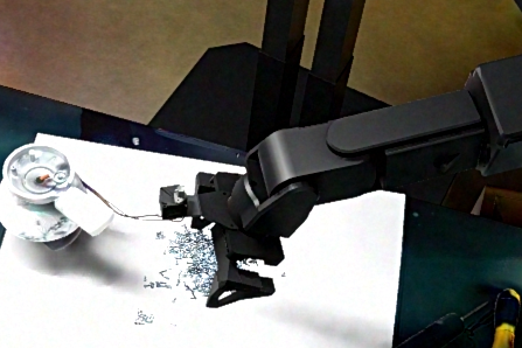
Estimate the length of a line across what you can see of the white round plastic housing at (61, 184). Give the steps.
True span ~ 14.2 cm
Edges: (8, 157), (114, 211)
Span in pixels = sqrt((114 - 8)**2 + (211 - 157)**2) = 119 px
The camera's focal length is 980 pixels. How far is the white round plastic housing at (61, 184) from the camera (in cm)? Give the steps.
Depth = focal length * true span / span in pixels = 980 * 14.2 / 119 = 116.9 cm
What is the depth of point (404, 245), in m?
1.293
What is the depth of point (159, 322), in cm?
118.2
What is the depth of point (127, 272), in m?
1.218
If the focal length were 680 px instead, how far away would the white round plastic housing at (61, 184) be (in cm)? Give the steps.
Depth = focal length * true span / span in pixels = 680 * 14.2 / 119 = 81.1 cm
